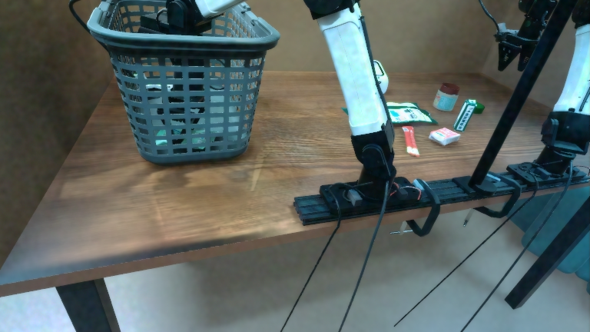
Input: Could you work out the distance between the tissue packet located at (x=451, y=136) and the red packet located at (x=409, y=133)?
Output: Around 4.4 inches
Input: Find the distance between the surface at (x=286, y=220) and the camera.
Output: Around 23.8 inches
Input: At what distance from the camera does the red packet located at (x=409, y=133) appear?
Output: Around 36.8 inches
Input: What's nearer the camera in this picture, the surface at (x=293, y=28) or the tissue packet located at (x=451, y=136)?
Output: The tissue packet located at (x=451, y=136)
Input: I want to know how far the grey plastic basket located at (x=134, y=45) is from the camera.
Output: Around 19.1 inches
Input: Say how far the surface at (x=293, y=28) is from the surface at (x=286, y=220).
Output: Around 32.9 inches
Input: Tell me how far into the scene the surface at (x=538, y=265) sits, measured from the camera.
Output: Around 50.1 inches
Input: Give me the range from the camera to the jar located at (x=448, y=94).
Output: Around 43.1 inches
